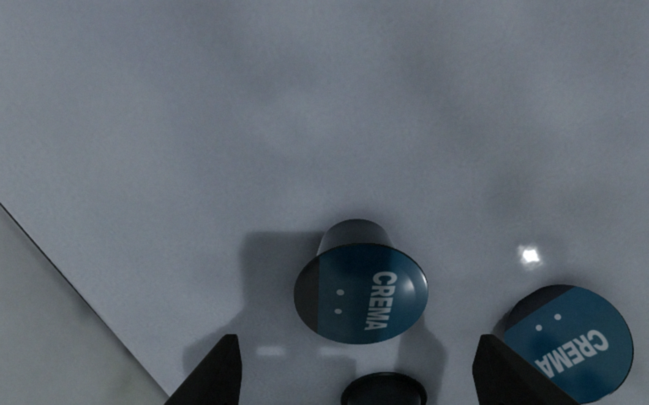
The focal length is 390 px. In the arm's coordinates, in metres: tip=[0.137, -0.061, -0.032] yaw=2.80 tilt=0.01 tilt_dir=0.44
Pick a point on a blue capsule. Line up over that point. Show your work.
Blue capsule: at (351, 255)
Spot straight below the gripper: (354, 309)
Offset right in the picture ≈ -0.002 m
Offset up in the picture ≈ 0.018 m
Picture right, in the arm's axes = (cos(yaw), sin(yaw)) = (cos(2.80), sin(2.80)) = (-0.942, 0.335)
Picture up, in the arm's axes = (-sin(yaw), cos(yaw)) = (-0.335, -0.942)
Move = offset right * picture right + offset up * picture up = -0.002 * (-0.942, 0.335) + 0.018 * (-0.335, -0.942) = (-0.004, -0.018) m
Target = tip + move = (0.137, -0.061) + (-0.004, -0.018) = (0.133, -0.079) m
Distance to move = sqrt((-0.004)^2 + (-0.018)^2) = 0.018 m
Lined up before moving (within 0.02 m)? 0.018 < 0.02, so yes
